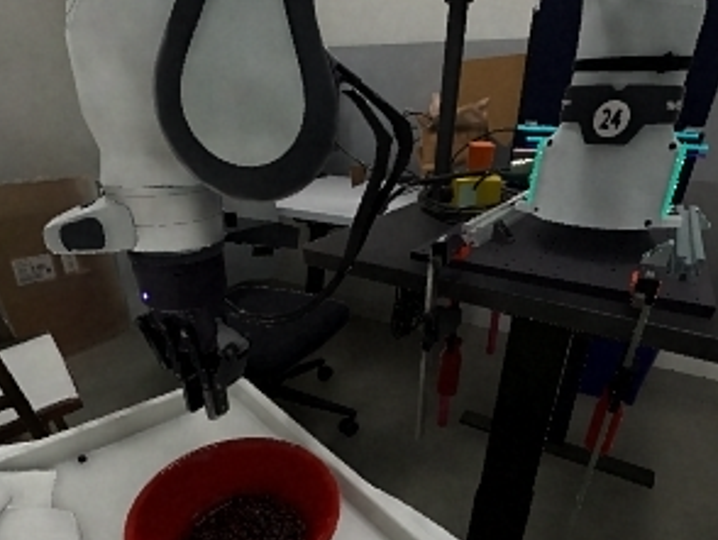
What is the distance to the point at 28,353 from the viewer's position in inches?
50.78

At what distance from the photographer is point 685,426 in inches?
65.62

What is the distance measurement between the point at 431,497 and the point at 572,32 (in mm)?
1203

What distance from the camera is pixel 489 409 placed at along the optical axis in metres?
1.752

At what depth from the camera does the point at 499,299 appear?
48.6 cm

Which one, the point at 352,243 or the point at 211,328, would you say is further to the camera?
the point at 352,243

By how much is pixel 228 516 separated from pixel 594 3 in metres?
0.613

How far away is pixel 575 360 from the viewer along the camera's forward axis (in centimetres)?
135.8

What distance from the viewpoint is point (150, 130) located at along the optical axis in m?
0.336

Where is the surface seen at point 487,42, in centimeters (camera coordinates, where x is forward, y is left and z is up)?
(198.1, -49.3, 81.5)

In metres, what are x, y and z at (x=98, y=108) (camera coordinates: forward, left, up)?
(0.331, 0.174, 0.097)

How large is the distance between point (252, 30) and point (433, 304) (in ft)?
1.108

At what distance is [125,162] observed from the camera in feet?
1.120

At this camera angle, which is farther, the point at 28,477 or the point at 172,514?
the point at 28,477

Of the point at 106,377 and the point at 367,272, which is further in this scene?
the point at 106,377

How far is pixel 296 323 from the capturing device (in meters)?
1.424

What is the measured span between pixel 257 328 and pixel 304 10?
1.210 metres
